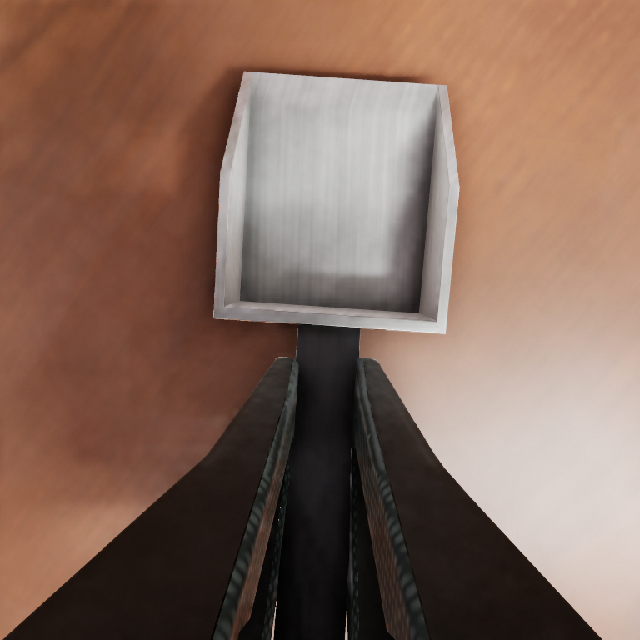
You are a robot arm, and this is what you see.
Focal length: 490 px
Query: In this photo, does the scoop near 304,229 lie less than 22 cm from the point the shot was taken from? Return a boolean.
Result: true
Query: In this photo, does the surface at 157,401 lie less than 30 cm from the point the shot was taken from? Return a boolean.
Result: true
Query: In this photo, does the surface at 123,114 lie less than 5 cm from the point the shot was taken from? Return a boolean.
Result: false
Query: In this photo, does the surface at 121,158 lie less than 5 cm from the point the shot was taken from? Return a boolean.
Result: false
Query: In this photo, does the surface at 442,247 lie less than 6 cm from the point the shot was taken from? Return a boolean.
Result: false
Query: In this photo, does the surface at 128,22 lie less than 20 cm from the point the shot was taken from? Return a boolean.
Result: true
